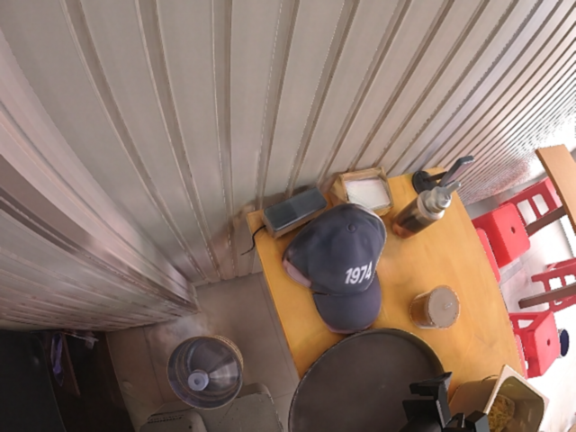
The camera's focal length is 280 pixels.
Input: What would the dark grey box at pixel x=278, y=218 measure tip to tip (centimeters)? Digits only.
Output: 13.5
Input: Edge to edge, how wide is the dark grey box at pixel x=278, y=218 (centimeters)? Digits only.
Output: 6.2
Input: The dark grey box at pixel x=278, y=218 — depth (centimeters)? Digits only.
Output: 53.1
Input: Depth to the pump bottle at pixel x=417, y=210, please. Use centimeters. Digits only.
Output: 51.9
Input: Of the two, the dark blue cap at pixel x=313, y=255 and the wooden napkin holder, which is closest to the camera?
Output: dark blue cap
